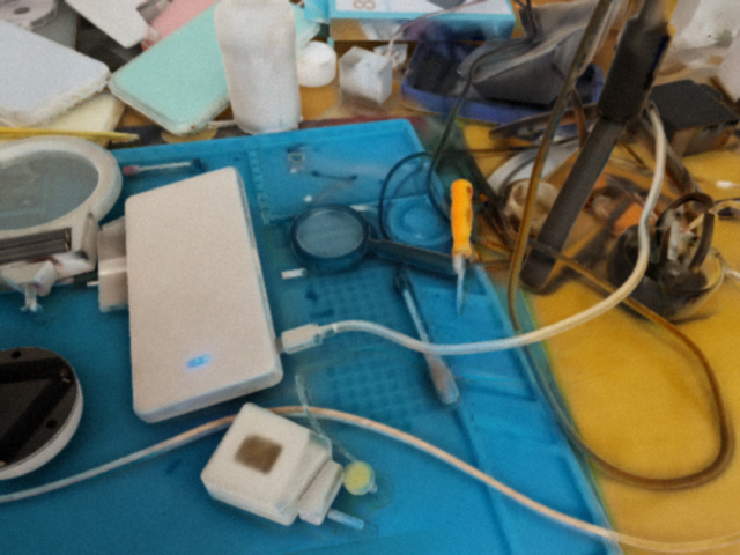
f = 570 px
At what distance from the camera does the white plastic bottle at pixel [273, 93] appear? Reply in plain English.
Approximately 43.0 cm.

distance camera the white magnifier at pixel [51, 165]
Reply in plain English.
About 40.4 cm.

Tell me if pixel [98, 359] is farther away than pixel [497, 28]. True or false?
false

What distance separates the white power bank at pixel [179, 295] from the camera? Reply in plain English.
Looks like 32.3 cm.

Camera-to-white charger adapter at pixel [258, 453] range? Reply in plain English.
Roughly 26.4 cm.

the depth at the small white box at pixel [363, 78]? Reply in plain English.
48.2 cm.

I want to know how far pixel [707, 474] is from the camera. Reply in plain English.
Depth: 29.1 cm.

